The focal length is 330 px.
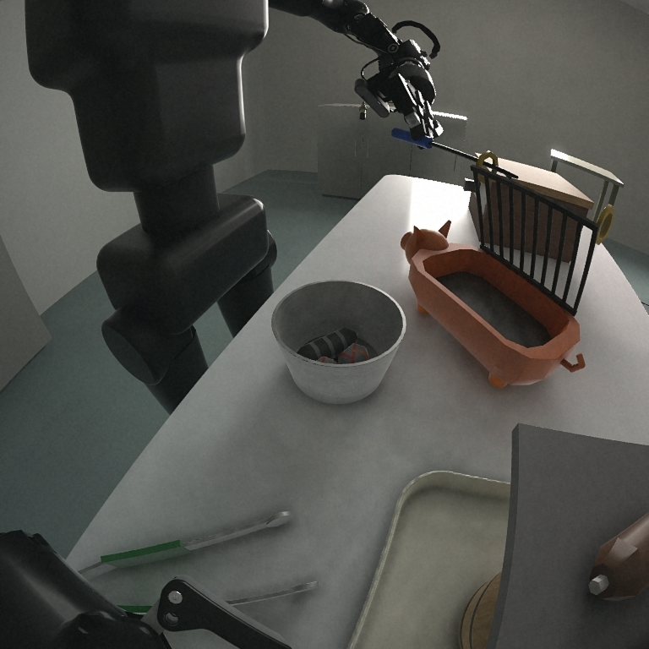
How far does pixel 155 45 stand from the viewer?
209mm

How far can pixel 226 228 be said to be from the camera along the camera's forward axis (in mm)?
444

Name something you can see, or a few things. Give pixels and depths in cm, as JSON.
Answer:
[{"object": "poker", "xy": [423, 143], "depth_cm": 37.2}, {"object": "pig-shaped grill", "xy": [544, 333], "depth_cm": 29.8}, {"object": "pail", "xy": [301, 310], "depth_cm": 31.0}]

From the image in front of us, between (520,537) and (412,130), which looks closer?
(520,537)

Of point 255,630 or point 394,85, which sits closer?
point 255,630

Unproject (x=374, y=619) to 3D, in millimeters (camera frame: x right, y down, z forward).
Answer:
(31, 181, 141)

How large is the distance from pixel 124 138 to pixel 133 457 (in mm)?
1066

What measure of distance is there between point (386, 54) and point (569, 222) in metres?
0.45

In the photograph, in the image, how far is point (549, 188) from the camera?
417mm

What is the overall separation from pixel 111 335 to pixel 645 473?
543 mm

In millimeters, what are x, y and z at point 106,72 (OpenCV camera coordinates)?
(-219, -253, 205)

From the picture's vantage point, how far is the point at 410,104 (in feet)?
1.20

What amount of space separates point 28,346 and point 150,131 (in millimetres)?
1673

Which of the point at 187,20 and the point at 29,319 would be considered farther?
the point at 29,319

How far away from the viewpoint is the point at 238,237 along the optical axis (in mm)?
470

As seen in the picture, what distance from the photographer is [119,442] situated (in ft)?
3.26

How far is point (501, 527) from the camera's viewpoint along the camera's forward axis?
180 millimetres

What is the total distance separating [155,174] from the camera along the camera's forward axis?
0.30 m
